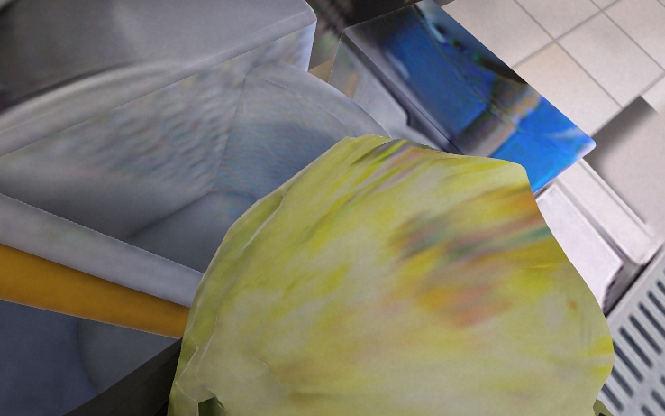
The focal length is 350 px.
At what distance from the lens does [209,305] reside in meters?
0.07

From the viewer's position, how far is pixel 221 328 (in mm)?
64

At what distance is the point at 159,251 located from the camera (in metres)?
0.33

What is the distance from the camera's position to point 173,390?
0.07 m

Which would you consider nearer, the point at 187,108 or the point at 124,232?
the point at 187,108

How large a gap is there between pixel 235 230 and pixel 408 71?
41.2 cm

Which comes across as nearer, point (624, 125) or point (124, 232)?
point (124, 232)

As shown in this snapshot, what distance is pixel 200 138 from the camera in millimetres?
269

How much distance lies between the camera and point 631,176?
2.120 feet

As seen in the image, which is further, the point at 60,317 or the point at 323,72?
the point at 323,72

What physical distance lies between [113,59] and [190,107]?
49 mm

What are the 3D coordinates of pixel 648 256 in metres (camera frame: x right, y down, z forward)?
(0.532, 0.082, 0.591)

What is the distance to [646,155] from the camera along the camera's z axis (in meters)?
0.67

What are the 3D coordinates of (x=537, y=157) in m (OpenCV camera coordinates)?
(0.255, -0.063, 0.435)

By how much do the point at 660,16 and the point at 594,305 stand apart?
3.906ft

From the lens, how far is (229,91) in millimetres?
244

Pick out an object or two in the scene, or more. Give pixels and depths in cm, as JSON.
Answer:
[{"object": "light grey pole", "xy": [130, 259], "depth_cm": 21.2}]
